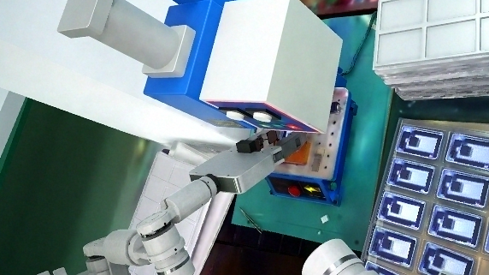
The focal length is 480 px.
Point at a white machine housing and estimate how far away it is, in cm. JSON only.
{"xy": [281, 54], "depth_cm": 82.8}
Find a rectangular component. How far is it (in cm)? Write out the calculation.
Location: (387, 239)
Edges: (372, 240), (414, 253)
Apparent size = √((414 − 372)² + (253 − 240)²) = 44 px
Physical size ≈ 10.3 cm
Depth = focal length × physical size / apparent size = 480 × 10.3 / 44 = 112.4 cm
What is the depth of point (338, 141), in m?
1.182
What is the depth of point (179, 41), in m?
0.890
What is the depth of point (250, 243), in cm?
181.0
